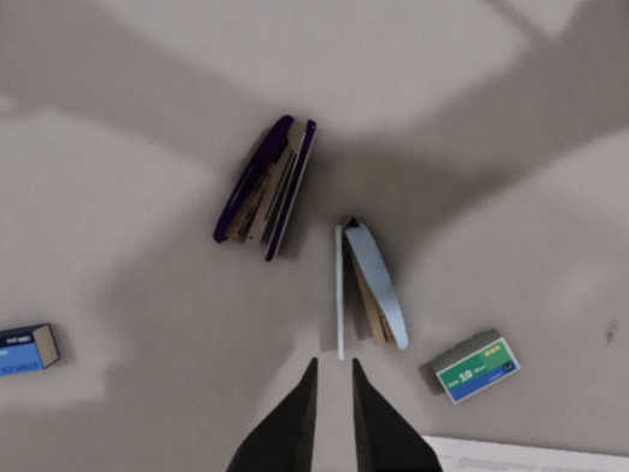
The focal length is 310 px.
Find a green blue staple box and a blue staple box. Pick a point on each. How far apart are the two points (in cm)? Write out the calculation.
Green blue staple box: at (459, 372), depth ~ 21.3 cm
Blue staple box: at (42, 351), depth ~ 21.5 cm
Difference in the image plane ~ 29.0 cm
Depth difference = 21.5 - 21.3 = 0.2 cm
Straight-line distance = sqrt(difference in the image plane**2 + depth difference**2) = sqrt(29.0**2 + 0.2**2) = 29.0 cm
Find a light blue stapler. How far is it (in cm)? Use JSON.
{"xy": [367, 264], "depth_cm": 19.7}
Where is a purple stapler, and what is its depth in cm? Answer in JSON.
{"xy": [280, 149], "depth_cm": 19.0}
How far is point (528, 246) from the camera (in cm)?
21.5
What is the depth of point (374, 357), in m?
0.227
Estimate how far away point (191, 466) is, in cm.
23.9
